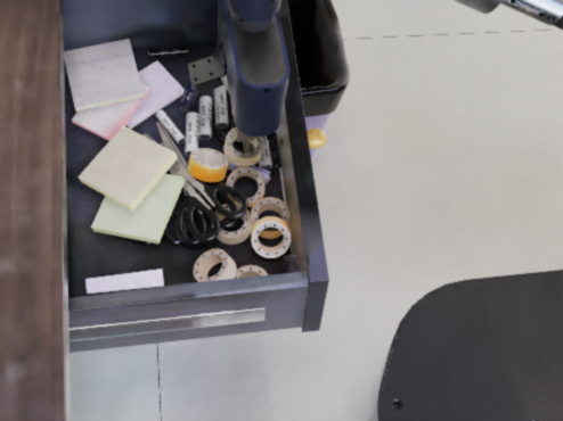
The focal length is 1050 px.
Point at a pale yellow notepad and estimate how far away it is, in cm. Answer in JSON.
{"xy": [131, 156], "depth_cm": 111.1}
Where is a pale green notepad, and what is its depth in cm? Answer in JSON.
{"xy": [149, 215], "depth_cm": 108.3}
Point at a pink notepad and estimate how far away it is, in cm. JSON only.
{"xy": [98, 123], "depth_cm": 113.9}
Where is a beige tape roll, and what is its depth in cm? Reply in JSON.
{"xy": [231, 157], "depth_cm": 111.8}
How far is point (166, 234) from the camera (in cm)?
109.3
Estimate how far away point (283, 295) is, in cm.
99.6
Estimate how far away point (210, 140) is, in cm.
115.6
